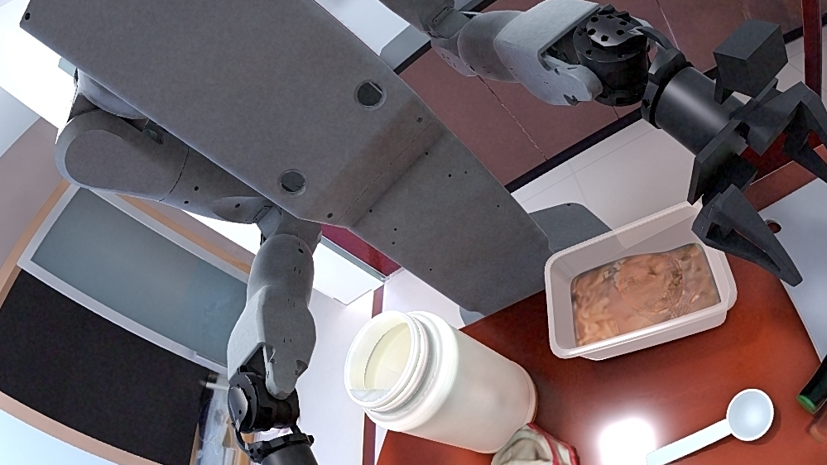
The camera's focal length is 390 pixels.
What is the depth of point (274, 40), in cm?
27.5
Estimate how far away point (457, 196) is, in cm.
50.6
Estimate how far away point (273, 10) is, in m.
0.258
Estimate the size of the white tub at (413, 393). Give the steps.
Actual size ≈ 20.1 cm
Opposite edges: (354, 338), (514, 433)
Size in pixels = √((514 - 354)² + (433 - 338)²) = 186 px
